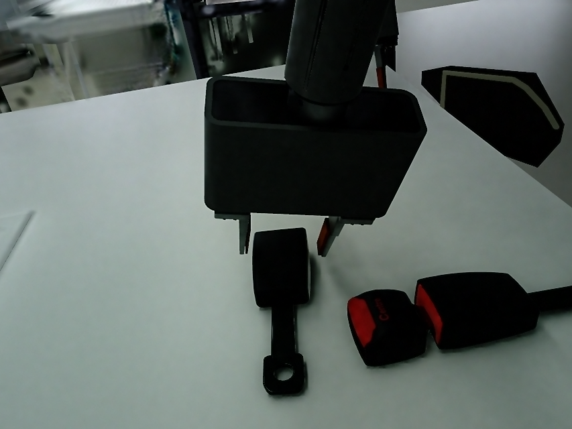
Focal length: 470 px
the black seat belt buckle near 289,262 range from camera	400 mm.
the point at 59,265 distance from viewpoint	484 mm.
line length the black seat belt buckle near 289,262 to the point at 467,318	146 mm.
